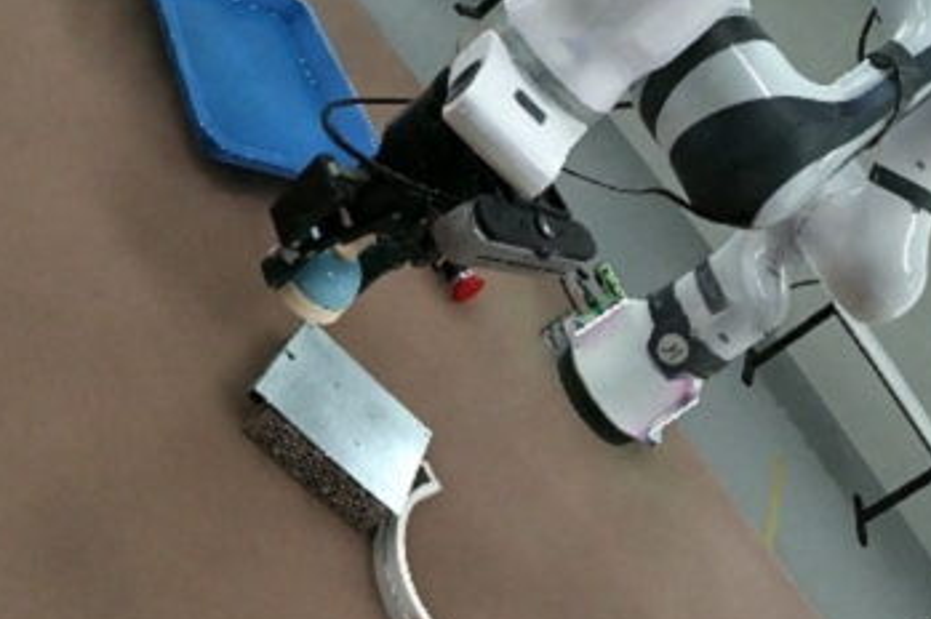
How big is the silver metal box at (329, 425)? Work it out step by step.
Physical span ≈ 13.0 cm
Edges: (266, 366), (406, 498)
Span in the image = √((406 − 266)² + (498 − 366)²) = 192 px
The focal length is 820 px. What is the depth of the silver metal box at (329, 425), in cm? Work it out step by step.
Distance = focal length × physical span / span in the image = 820 × 13.0 / 192 = 55.5 cm
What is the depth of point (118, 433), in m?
0.43
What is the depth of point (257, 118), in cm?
75.7
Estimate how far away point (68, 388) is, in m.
0.42
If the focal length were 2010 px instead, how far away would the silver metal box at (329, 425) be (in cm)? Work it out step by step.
Distance = focal length × physical span / span in the image = 2010 × 13.0 / 192 = 136.1 cm
